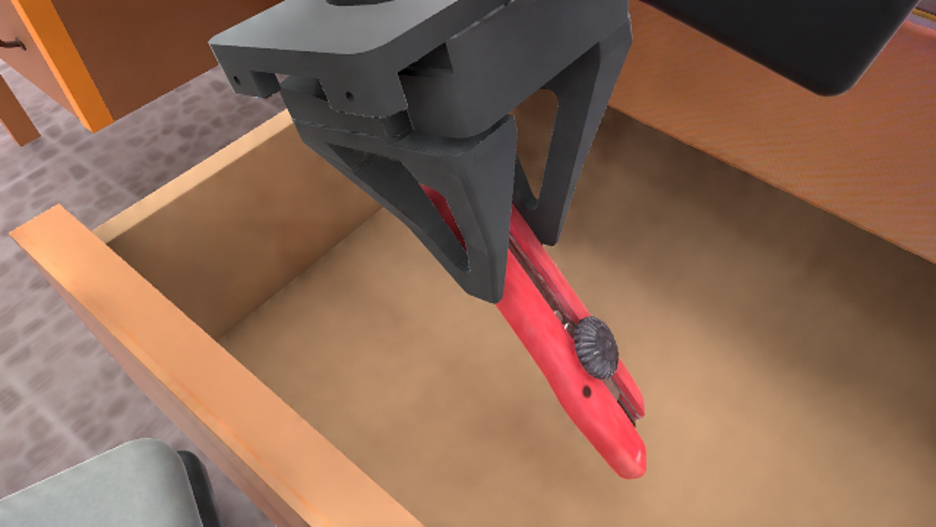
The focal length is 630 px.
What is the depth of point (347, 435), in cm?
27.5
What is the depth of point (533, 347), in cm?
21.2
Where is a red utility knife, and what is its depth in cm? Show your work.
Pixel: (569, 352)
Edge pixels: (537, 365), (604, 322)
Apparent span = √((604 - 537)² + (365 - 322)²) = 80 px
True span ≈ 2.9 cm
Distance = focal length × true span / apparent span = 630 × 2.9 / 80 = 22.8 cm
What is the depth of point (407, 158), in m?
0.147
